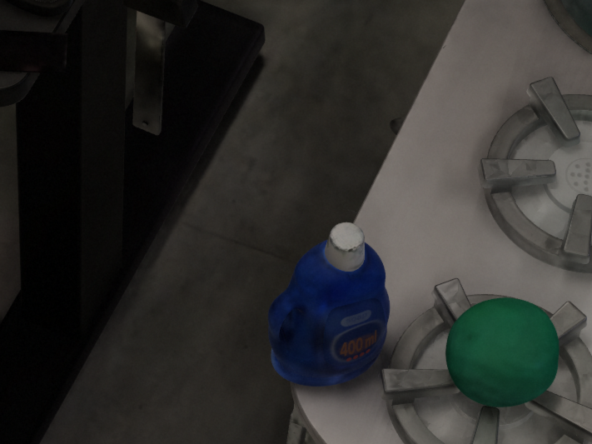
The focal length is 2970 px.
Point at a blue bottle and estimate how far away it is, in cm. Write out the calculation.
Location: (345, 338)
Endpoints: (268, 313), (389, 313)
Span in pixels = 389 - 268 = 121 px
Real span: about 7.4 cm
Depth = focal length * real span / span in pixels = 2970 * 7.4 / 121 = 181.6 cm
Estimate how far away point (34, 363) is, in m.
2.26
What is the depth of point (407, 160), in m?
1.89
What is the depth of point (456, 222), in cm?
187.2
